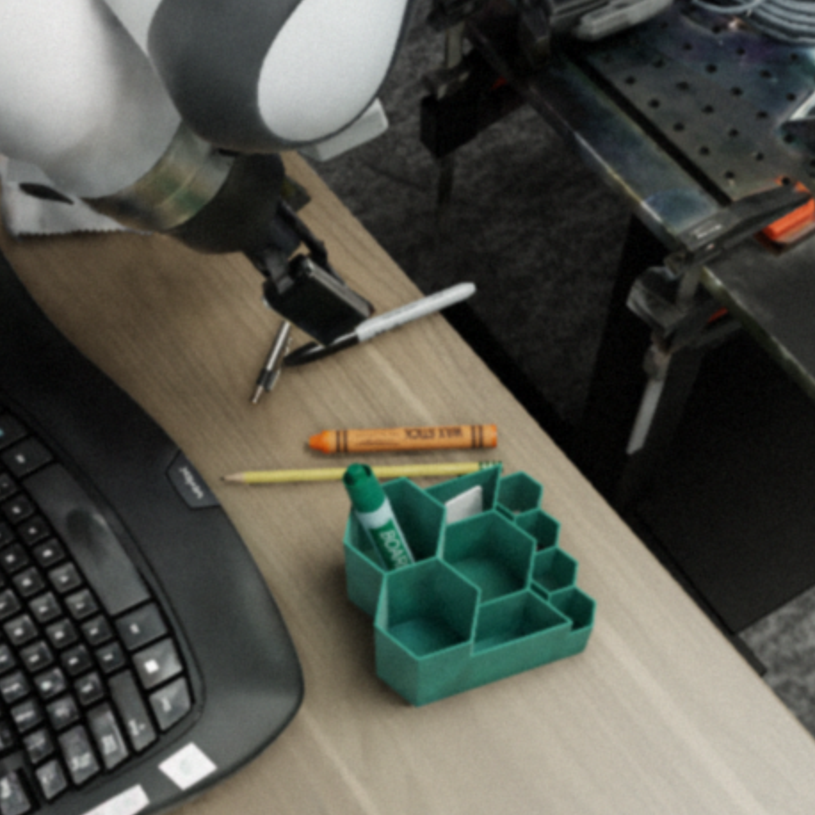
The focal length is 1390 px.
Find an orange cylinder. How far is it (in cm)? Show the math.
Position in the image: (422, 440)
Edge pixels: (309, 442), (496, 435)
Apparent size = √((496 - 309)² + (442 - 435)²) = 187 px
Physical size ≈ 11.6 cm
Distance from the camera = focal length · physical size / apparent size = 1390 · 11.6 / 187 = 86.2 cm
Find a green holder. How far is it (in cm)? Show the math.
Position in the image: (490, 561)
Edge pixels: (361, 608), (558, 542)
Apparent size = √((558 - 361)² + (608 - 542)²) = 208 px
Physical size ≈ 12.5 cm
Distance from the camera = focal length · physical size / apparent size = 1390 · 12.5 / 208 = 83.5 cm
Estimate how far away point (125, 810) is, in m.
0.758
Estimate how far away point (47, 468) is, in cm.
85.8
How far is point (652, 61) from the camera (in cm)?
97.2
